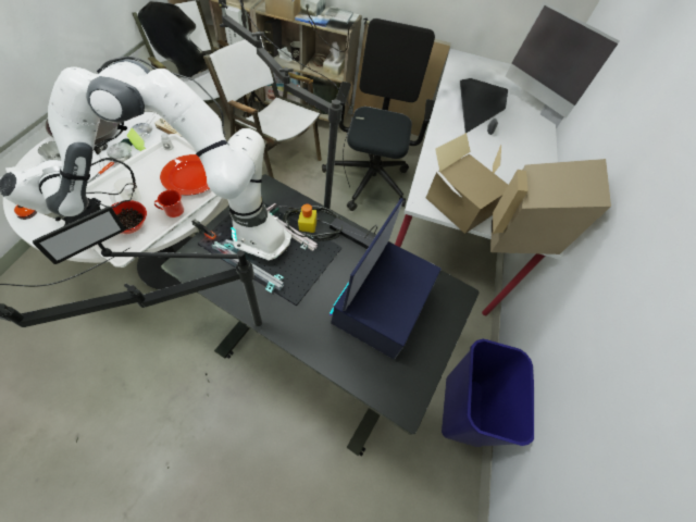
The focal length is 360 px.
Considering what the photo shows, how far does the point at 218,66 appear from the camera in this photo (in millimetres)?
2235

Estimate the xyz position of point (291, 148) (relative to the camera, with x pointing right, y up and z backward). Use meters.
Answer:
(-0.452, 0.908, -2.890)

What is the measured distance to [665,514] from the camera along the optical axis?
835 millimetres

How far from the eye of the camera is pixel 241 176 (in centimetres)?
101.6

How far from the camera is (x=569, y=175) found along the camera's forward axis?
137.4 centimetres

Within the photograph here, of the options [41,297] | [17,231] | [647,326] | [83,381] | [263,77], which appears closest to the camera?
[647,326]

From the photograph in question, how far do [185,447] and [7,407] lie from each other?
87.0 centimetres

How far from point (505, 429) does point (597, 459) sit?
0.588m

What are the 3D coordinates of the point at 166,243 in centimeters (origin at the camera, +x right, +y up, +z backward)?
(-72.8, 7.2, -143.9)

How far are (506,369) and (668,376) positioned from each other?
2.844ft

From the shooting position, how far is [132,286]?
0.813 metres

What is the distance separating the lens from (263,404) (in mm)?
1824

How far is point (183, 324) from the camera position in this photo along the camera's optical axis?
2.004 metres

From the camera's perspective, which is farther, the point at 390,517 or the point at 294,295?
the point at 390,517

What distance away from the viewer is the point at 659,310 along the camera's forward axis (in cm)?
102.6

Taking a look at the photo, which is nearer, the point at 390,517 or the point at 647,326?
the point at 647,326

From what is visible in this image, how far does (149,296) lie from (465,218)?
125.9 cm
